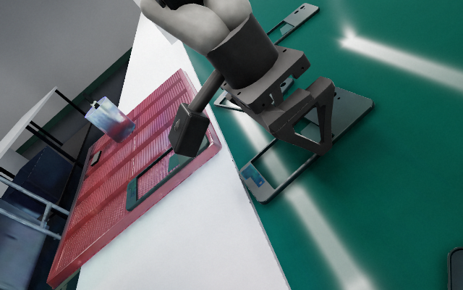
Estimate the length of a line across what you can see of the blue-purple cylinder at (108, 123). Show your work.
Real size ~ 6.1 cm
Edges: (102, 131), (120, 110)
Size in the image = sqrt((120 - 102)**2 + (131 - 110)**2) = 28 px
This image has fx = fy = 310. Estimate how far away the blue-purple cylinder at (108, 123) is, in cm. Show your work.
Depth = focal length * real size / size in the image = 310 * 6.1 / 28 = 67.5 cm
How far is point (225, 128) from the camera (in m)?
0.493
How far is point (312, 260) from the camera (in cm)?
25.4
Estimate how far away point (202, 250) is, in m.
0.334
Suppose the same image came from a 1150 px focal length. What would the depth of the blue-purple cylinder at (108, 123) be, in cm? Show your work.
Depth = focal length * real size / size in the image = 1150 * 6.1 / 28 = 250.5 cm
